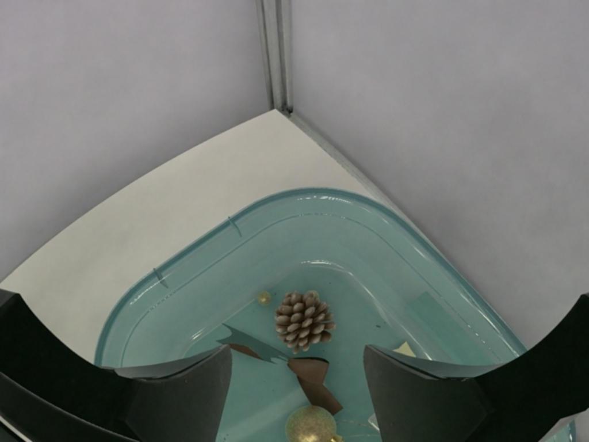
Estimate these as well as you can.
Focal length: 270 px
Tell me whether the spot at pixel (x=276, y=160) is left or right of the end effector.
left

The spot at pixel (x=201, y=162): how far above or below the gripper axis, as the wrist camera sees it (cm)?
up by 3.3 centimeters

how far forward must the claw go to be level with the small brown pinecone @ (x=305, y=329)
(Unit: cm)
5.7 centimeters

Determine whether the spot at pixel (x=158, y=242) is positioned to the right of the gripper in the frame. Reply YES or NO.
NO

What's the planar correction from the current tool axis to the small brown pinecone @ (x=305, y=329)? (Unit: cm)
right by 0.7 centimeters, down by 5.2 centimeters

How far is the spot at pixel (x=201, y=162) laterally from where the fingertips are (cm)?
left by 12.1 centimeters

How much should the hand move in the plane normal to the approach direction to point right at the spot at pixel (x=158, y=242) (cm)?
left by 15.0 centimeters, down by 3.2 centimeters

